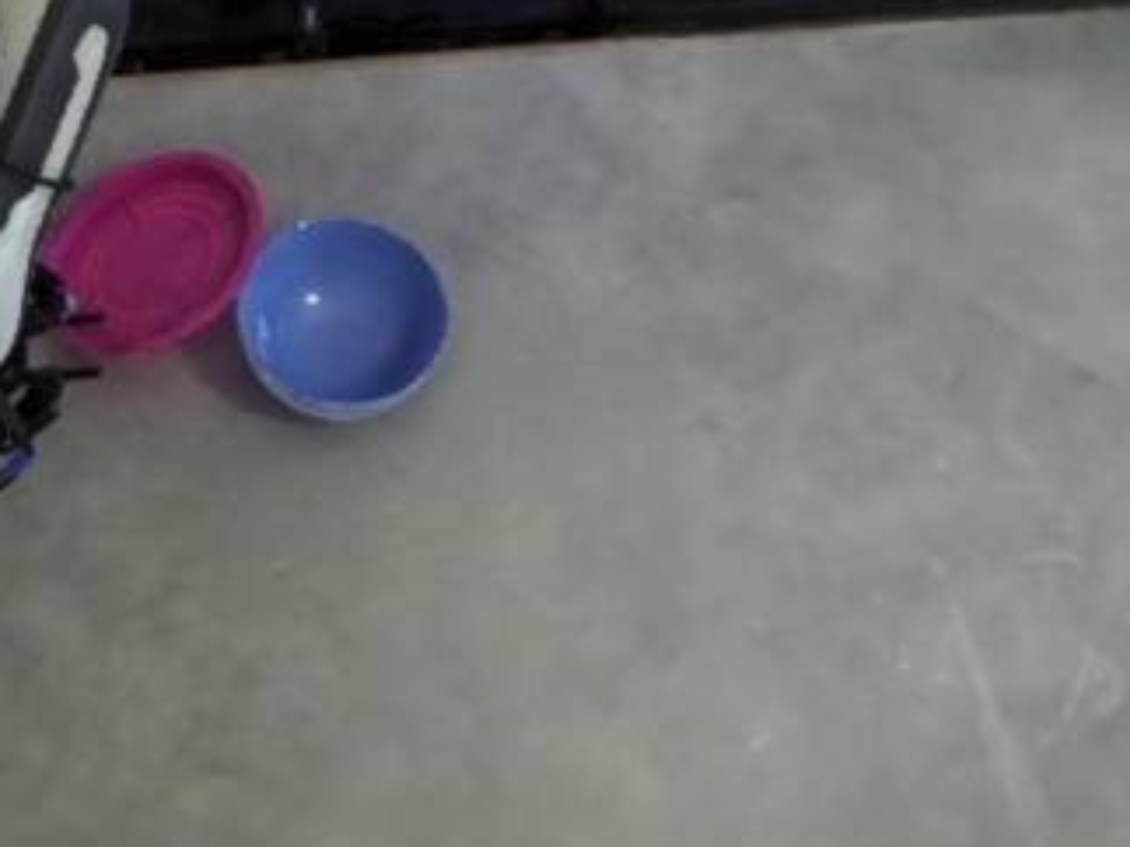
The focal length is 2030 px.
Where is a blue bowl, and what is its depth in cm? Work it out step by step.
Pixel: (334, 313)
Edge pixels: (266, 242), (412, 388)
Apparent span = sqrt((412 - 266)^2 + (388 - 242)^2) = 206 px
Real span ≈ 14.6 cm
Distance = focal length * real span / apparent span = 2030 * 14.6 / 206 = 143.9 cm
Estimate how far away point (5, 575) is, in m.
1.38
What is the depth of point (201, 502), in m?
1.43
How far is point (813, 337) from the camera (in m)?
1.57
